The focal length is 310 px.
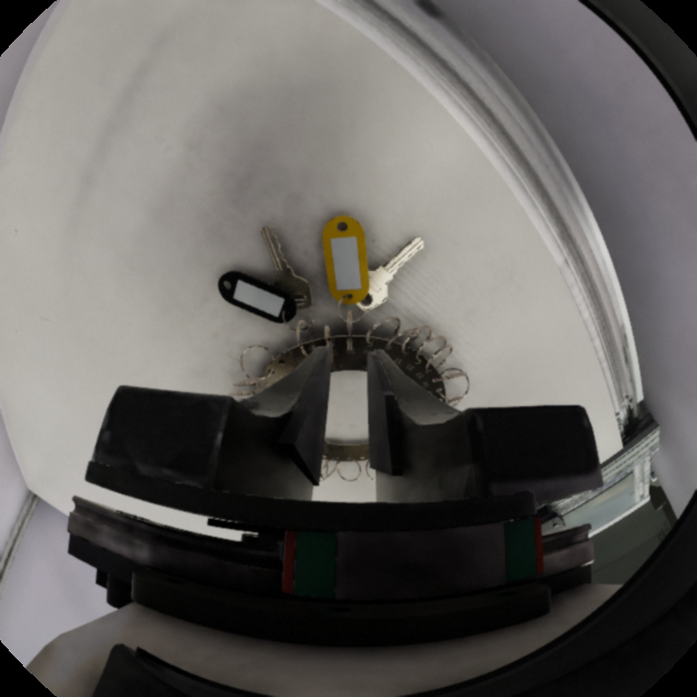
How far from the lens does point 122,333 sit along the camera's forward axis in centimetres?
19.0

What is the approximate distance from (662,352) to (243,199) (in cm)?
37.2

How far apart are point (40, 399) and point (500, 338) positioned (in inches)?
18.69

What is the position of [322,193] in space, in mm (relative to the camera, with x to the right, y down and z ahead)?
(-13, -77, 142)

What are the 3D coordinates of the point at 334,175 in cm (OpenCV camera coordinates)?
(-0.7, -8.4, 13.7)

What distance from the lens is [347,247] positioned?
6.11 inches

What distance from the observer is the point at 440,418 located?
0.068 metres

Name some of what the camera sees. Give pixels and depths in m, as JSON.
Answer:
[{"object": "black tag", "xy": [240, 294], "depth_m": 0.171}, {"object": "key", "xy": [297, 284], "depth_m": 0.167}, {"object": "oval ring plate", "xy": [417, 373], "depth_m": 0.198}, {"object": "yellow tag", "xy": [344, 267], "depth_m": 0.161}]

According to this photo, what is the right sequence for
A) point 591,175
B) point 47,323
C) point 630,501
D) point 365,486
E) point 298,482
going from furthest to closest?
point 630,501, point 365,486, point 47,323, point 591,175, point 298,482

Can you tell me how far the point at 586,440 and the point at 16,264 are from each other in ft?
1.110

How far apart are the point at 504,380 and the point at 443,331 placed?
7.3 centimetres

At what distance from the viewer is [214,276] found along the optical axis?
16.8 cm

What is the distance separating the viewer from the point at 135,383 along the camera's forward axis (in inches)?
8.63

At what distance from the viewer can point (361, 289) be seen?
0.167 m

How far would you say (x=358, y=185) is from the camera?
0.460ft

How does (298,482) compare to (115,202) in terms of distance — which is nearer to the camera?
(298,482)

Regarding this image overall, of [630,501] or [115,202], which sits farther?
[630,501]

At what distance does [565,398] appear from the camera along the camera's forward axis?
0.232 metres
